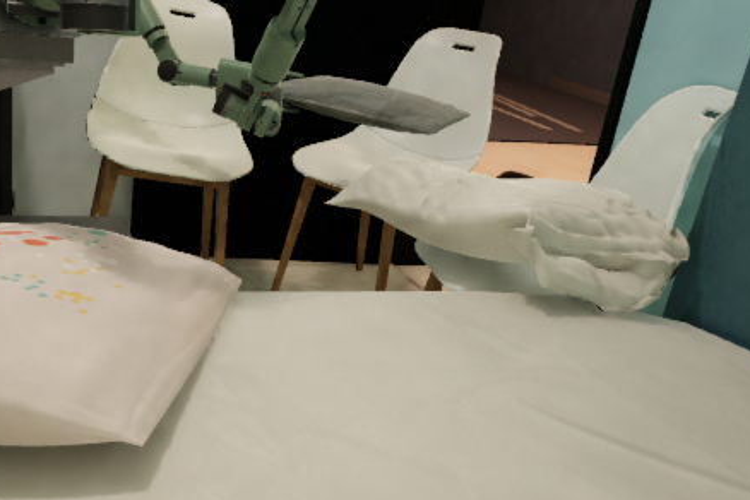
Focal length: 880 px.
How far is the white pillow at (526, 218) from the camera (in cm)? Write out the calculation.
True span ≈ 58.4 cm
Endpoints: (382, 162), (671, 274)
Span in the image = √((671 - 382)² + (274 - 162)²) = 310 px
Depth = focal length · true span / span in the image = 880 · 58.4 / 310 = 165.8 cm
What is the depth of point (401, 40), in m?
2.661
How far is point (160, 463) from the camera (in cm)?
91.6
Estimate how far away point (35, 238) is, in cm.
121.8
